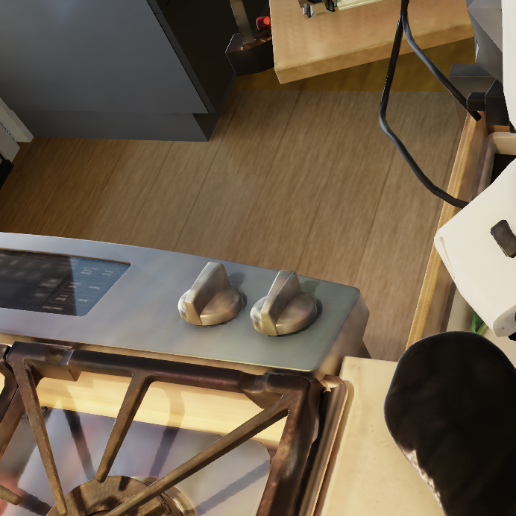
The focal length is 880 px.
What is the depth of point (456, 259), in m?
0.428
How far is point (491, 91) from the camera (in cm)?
51.4
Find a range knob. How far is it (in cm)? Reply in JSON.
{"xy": [284, 294], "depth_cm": 70.3}
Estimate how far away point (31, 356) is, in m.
0.725
